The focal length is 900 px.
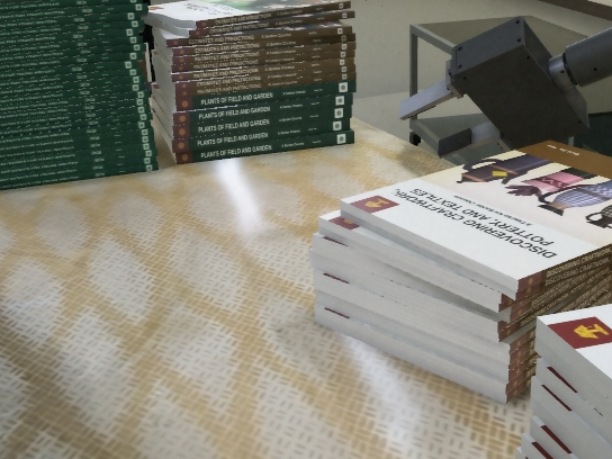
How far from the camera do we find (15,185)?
1.236 meters

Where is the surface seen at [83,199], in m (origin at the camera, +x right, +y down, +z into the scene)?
(-0.294, -0.040, 1.189)

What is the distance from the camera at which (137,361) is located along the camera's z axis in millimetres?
800

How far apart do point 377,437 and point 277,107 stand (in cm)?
72.0

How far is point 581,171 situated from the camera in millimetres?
845

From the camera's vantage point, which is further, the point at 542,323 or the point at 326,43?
the point at 326,43

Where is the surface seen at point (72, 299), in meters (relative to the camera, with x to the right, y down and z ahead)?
(-0.238, 0.072, 0.918)

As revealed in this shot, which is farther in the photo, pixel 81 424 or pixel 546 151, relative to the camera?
pixel 546 151

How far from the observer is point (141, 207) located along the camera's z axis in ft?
3.783

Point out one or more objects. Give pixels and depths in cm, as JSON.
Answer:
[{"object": "green schoolbook", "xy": [136, 102], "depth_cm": 125.2}]

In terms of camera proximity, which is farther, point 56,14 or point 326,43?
point 326,43

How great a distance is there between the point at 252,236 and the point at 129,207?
198 millimetres

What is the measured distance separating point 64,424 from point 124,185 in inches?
22.33

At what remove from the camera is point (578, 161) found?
0.872m

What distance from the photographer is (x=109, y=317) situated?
2.882 feet

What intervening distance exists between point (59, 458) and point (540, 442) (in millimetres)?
349

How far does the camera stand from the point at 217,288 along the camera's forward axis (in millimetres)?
929

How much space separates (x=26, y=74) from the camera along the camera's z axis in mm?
1202
